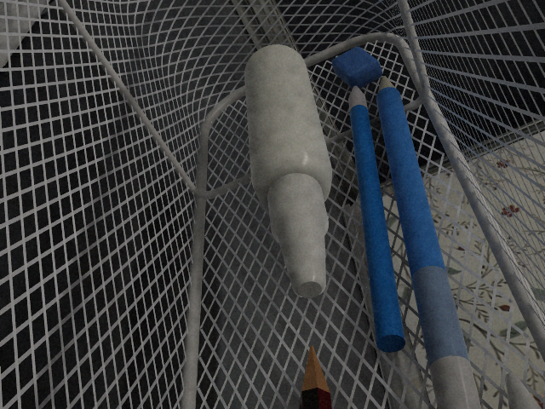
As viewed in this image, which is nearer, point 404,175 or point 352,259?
point 404,175

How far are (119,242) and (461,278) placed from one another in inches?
5.61

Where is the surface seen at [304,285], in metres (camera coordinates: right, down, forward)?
(0.008, 0.020, 0.153)

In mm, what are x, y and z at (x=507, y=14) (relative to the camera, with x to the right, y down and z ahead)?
(261, -211, 686)

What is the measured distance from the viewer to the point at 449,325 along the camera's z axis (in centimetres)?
13.7

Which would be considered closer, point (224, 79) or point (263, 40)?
point (224, 79)

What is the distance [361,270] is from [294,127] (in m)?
0.513

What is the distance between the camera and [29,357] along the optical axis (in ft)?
0.570

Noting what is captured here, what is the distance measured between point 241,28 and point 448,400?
1.879ft

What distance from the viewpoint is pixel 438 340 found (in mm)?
134

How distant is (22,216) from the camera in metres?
0.131

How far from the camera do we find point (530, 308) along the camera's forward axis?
0.138m

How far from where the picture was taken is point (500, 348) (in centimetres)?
52.7

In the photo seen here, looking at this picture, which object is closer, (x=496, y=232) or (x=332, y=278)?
(x=496, y=232)

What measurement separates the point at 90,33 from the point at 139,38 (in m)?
0.063

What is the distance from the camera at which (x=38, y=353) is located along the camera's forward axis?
0.178 m

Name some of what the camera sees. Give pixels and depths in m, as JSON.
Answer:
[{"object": "white bottle", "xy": [278, 129], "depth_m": 0.193}, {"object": "white mesh basket", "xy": [509, 271], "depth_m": 0.147}, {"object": "pencil", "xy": [312, 396], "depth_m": 0.137}, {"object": "thick blue pen", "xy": [420, 226], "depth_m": 0.162}]

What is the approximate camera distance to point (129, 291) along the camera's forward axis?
0.240 metres
